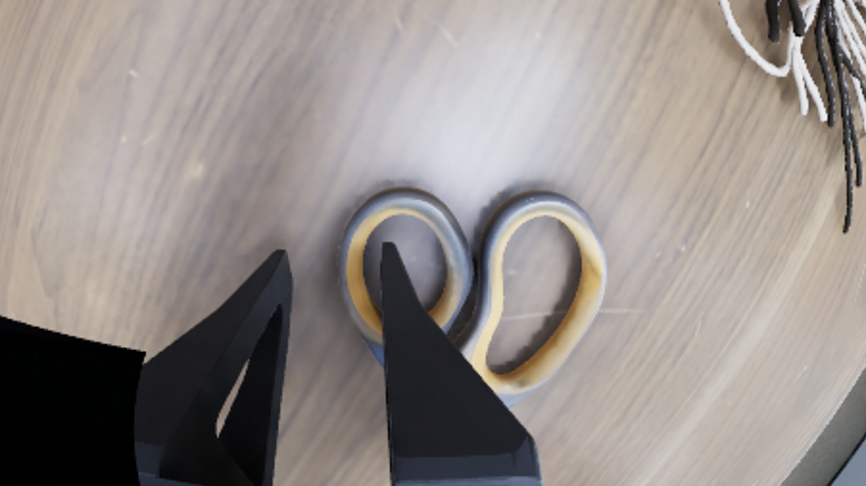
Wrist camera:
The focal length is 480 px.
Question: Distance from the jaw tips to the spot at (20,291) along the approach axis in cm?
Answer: around 0.6 centimetres

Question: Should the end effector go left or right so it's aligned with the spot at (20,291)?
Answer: left

